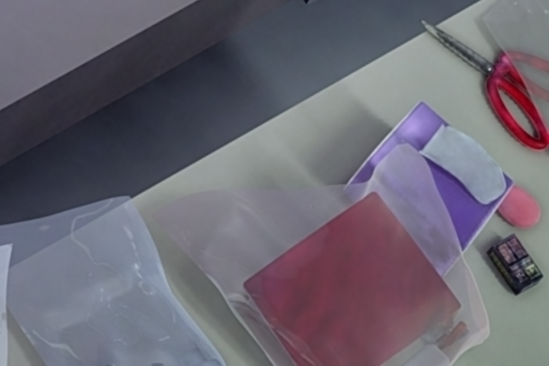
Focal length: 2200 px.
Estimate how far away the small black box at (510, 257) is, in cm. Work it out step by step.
True size ~ 5.1 cm
Opposite edges: (499, 241), (530, 287)
Apparent size = sqrt((530 - 499)**2 + (287 - 241)**2) = 55 px
Distance from the camera = focal length * true size / apparent size = 2200 * 5.1 / 55 = 204.0 cm
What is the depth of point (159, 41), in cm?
283.6
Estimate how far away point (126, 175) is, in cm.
286.9
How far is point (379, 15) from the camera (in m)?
3.12
